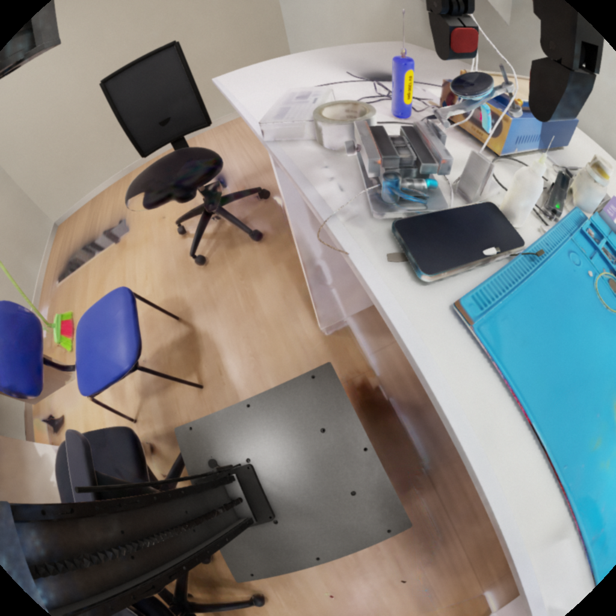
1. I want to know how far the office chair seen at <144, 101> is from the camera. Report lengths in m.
Approx. 0.997 meters.
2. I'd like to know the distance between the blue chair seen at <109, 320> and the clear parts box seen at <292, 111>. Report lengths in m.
Approx. 1.010 meters.
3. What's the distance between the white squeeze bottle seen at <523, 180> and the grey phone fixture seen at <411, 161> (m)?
Approx. 0.141 meters.
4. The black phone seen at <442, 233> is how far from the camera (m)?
Approx. 0.278 meters.
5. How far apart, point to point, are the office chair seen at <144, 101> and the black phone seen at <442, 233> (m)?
Approx. 1.615 meters.
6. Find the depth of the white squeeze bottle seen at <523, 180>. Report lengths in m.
Approx. 0.228 meters.
